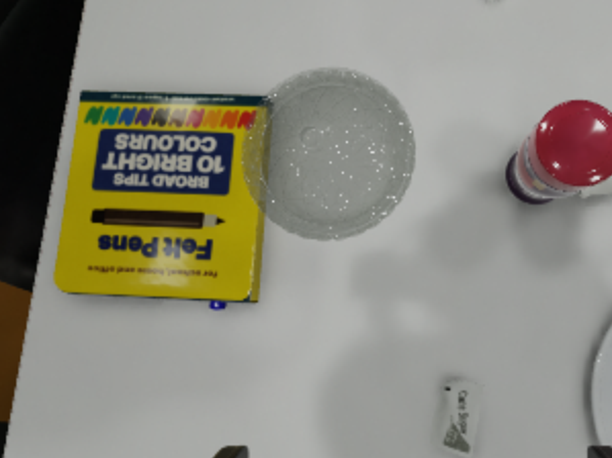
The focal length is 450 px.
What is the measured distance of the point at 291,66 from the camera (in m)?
0.39

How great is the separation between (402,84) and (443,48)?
4.8 cm

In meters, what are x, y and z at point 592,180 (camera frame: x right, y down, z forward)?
(0.156, -0.026, 0.213)

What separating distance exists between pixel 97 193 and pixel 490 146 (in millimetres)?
322

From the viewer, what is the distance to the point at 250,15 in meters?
0.41

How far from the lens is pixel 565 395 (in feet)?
1.05

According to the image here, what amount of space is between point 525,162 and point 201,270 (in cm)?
26.0

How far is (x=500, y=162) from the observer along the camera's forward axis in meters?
0.34

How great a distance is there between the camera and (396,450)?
0.36 metres

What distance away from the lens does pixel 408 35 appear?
36.5 centimetres

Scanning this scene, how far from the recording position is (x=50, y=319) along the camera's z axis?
0.45 m

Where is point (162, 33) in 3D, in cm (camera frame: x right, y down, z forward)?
(-11.8, -17.6, 43.0)

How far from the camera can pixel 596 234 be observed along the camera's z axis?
1.032 ft

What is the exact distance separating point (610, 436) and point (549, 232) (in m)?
0.16

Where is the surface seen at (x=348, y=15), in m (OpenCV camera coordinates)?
(0.041, -0.188, 0.381)

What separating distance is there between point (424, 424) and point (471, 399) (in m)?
0.04

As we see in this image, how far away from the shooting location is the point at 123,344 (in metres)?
0.42

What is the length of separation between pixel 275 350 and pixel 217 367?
4.8 centimetres
